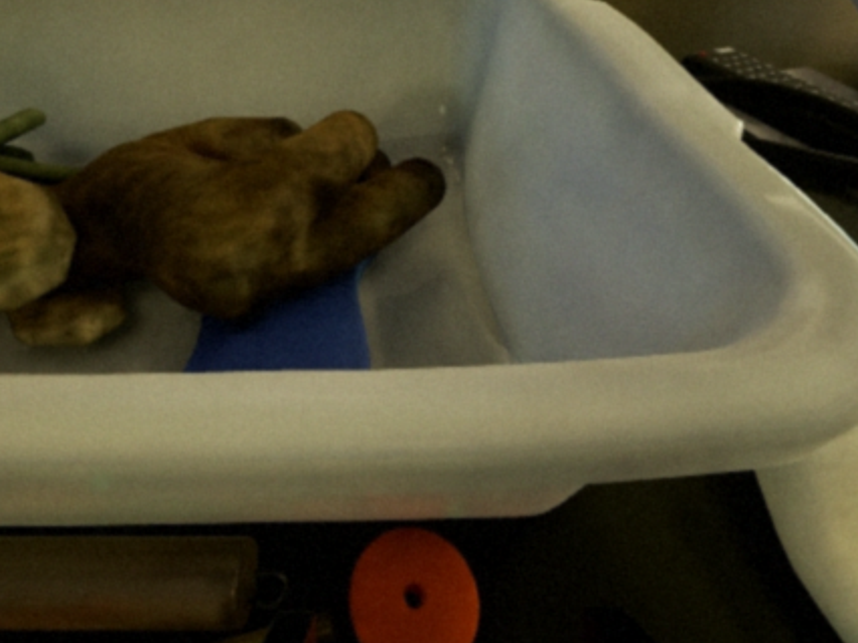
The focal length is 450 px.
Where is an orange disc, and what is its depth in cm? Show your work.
Pixel: (448, 587)
Endpoints: (348, 604), (478, 604)
Span in the image = 478 - 348 = 130 px
Actual span ≈ 3.4 cm
Depth = focal length × actual span / span in the image = 450 × 3.4 / 130 = 11.8 cm
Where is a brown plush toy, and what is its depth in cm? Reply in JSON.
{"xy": [301, 200], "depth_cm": 15.1}
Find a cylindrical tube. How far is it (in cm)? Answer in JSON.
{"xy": [139, 593], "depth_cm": 11.1}
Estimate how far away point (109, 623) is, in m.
0.112
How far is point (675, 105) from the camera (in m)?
0.108
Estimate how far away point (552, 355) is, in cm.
15.0
